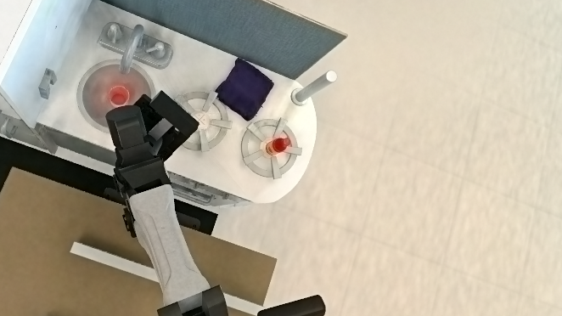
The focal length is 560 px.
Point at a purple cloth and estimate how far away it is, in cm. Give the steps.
Position in the image: (247, 102)
Opposite edges: (231, 109), (258, 70)
Size in the image = √((258 − 231)² + (109 − 70)²) = 47 px
Real size ≈ 11.3 cm
Depth = focal length × real size / size in the image = 560 × 11.3 / 47 = 134.6 cm
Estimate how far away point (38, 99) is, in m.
1.082
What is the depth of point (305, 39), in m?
1.085
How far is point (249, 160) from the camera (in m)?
1.222
